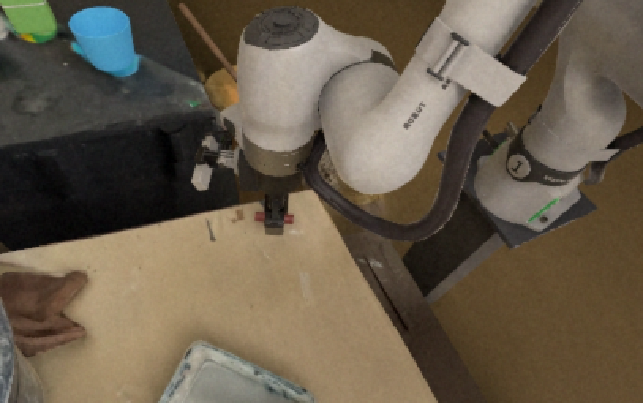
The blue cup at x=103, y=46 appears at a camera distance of seven hundred ninety-five millimetres.
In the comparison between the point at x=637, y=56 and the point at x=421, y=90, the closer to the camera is the point at x=421, y=90.
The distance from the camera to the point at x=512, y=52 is two hundred fifty-nine millimetres.
